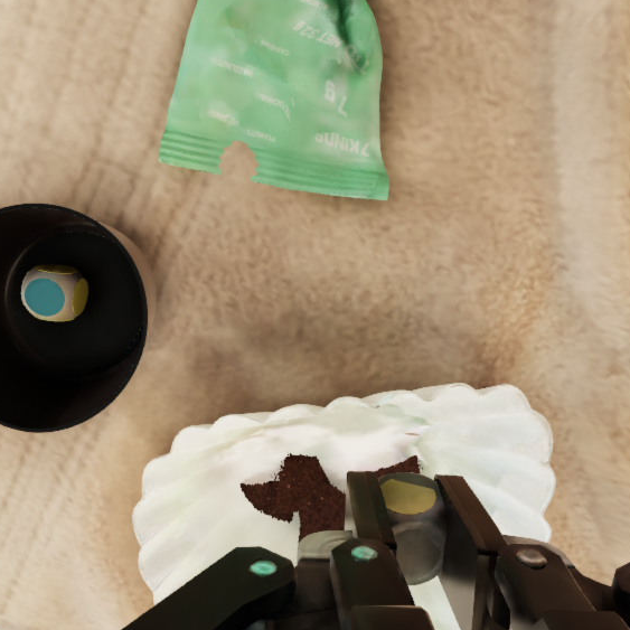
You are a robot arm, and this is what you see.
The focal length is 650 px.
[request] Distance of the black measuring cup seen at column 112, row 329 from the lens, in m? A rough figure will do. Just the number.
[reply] 0.27
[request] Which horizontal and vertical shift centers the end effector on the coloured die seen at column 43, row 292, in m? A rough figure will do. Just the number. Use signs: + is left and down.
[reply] [+0.12, -0.04]
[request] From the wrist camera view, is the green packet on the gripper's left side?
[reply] Yes
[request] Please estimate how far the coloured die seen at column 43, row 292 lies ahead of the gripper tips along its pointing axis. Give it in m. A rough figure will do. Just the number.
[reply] 0.10
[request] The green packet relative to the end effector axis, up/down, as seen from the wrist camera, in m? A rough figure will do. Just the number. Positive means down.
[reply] -0.12
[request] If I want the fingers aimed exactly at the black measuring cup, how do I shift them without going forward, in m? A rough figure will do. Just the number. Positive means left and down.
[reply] [+0.10, -0.02]
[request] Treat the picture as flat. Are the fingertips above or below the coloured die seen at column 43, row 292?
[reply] Below
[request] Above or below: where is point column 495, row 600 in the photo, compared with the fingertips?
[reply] Below
